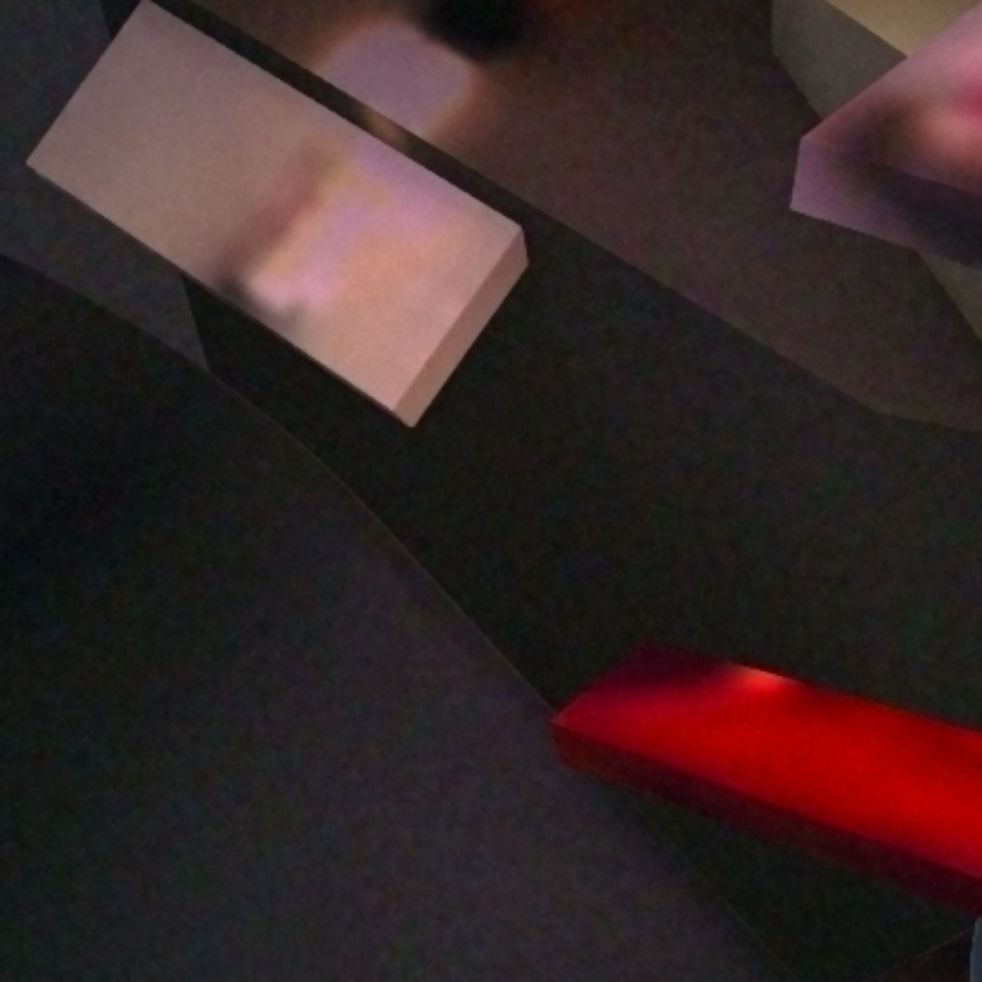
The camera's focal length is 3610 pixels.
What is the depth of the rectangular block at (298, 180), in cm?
91.1
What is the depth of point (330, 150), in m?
0.90
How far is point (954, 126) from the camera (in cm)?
73.0
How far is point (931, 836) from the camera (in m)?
0.68
